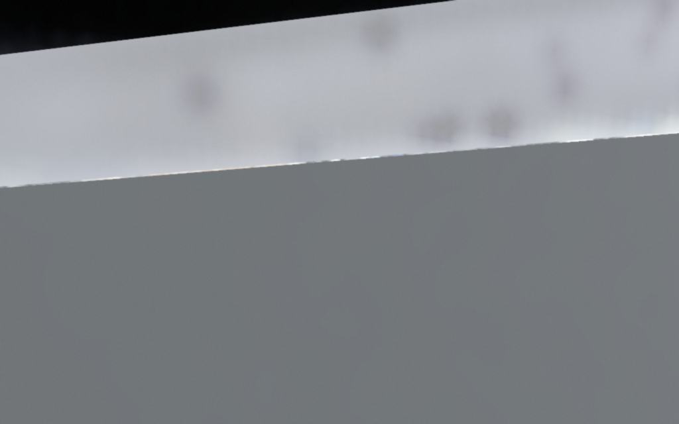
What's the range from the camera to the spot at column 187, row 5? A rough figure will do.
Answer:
About 2.2 m from the camera.
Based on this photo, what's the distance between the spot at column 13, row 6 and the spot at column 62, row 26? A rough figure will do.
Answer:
Close to 0.1 m.
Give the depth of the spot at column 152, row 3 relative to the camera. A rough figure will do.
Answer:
Roughly 2.2 m.
